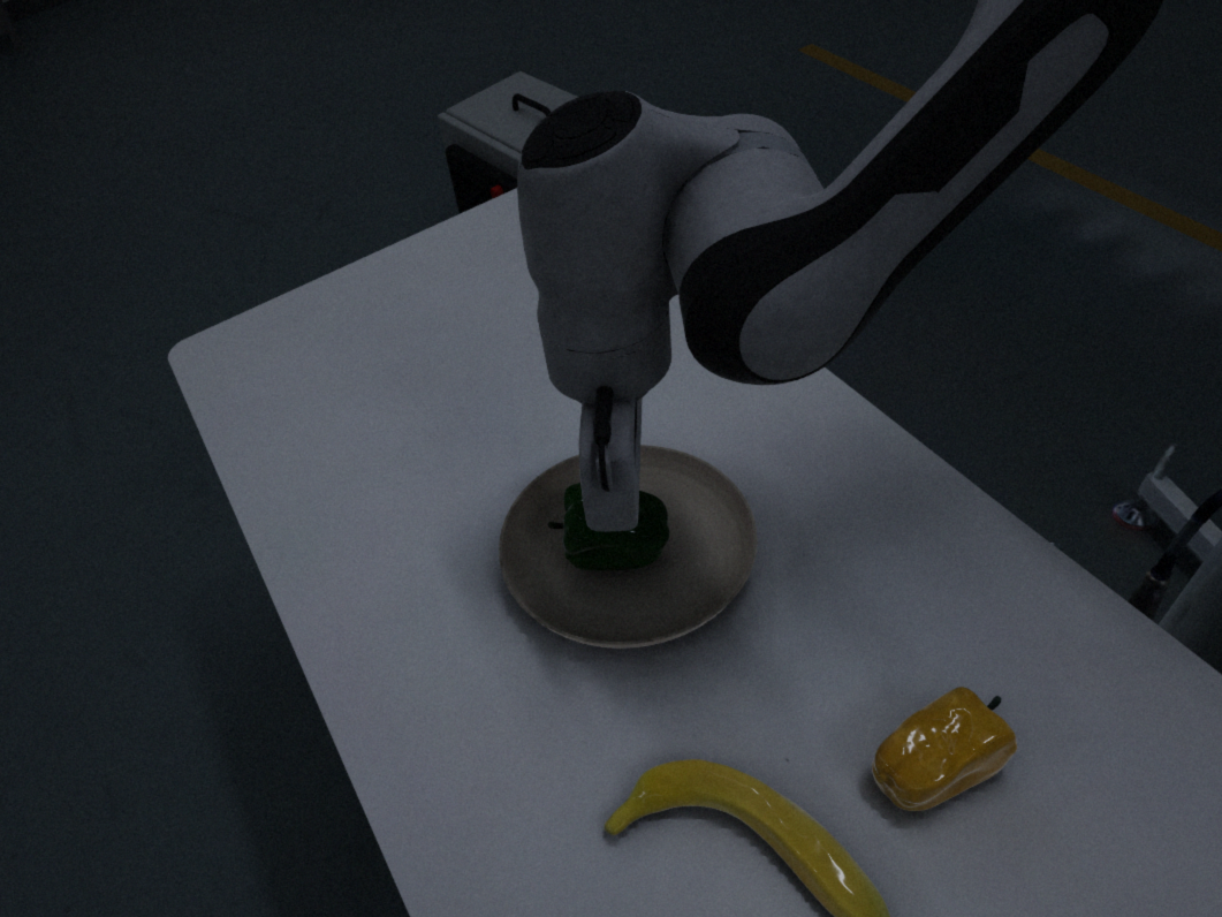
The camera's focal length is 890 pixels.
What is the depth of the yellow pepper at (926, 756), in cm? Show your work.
Actual span ≈ 9.3 cm
Edges: (876, 783), (1001, 717)
Apparent span = √((1001 − 876)² + (783 − 717)²) = 141 px
Depth = focal length × actual span / apparent span = 890 × 9.3 / 141 = 58.7 cm
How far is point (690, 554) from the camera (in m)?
0.793
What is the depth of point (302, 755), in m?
1.660
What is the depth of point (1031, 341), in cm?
196.0
